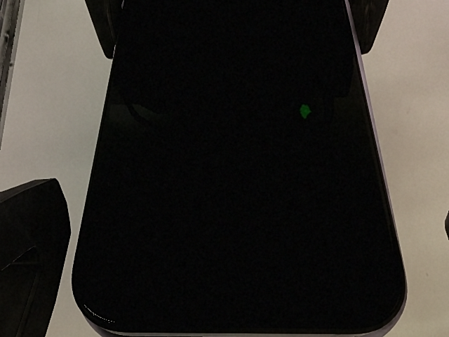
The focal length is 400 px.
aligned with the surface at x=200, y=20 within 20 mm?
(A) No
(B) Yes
A
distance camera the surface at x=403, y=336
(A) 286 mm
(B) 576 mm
A
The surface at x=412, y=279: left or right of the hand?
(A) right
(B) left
A
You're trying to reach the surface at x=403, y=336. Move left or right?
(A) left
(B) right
B
